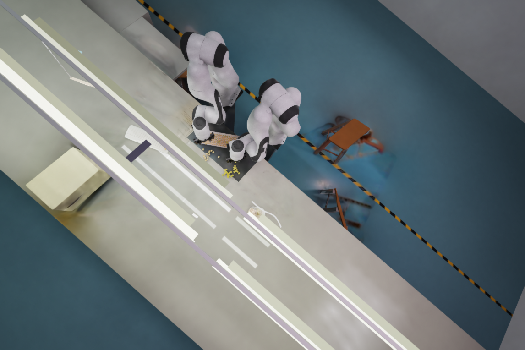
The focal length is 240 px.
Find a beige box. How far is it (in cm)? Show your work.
Pixel: (85, 176)
Opposite edges: (52, 163), (84, 199)
Apparent size = sqrt((84 - 52)^2 + (199 - 163)^2) = 48 px
Physical size ≈ 26.3 cm
Distance = focal length * physical size / apparent size = 240 * 26.3 / 48 = 131.5 cm
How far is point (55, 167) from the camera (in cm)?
132.7
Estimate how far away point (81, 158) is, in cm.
135.7
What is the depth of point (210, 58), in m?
1.053
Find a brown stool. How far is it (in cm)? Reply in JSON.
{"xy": [342, 135], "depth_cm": 219.1}
